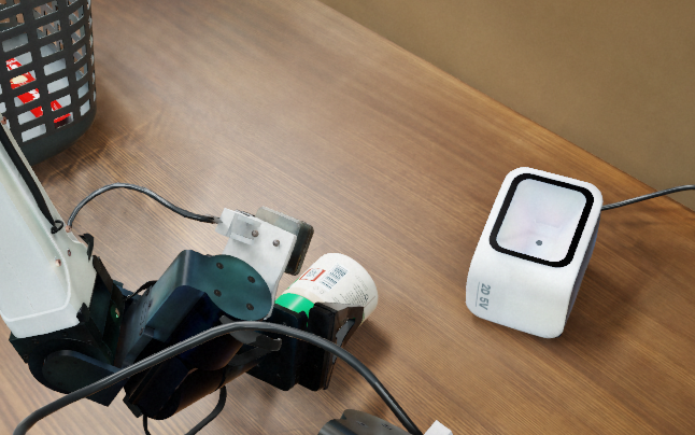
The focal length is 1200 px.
Which is farther from the spot the photo was taken from, the point at (331, 100) or the barcode scanner @ (530, 205)?
=> The point at (331, 100)
Along the viewing direction, how far away is the point at (107, 428)? (in centimeters)
=> About 97.1 cm
Find the distance between the point at (619, 248) and the camera. (in centimeters)
=> About 111.9 cm
If I'm looking through this camera, how far away is the point at (658, 279)? (in centimeters)
=> About 108.7 cm
what depth is the point at (192, 326) at
(in centimeters)
=> About 79.7 cm
Is the point at (461, 326) more remote from the camera than the point at (66, 364)? Write 1 for yes and 0 for no.
=> 1
Find the distance between the barcode scanner @ (530, 205) and the point at (107, 428). (in centimeters)
=> About 41.5 cm
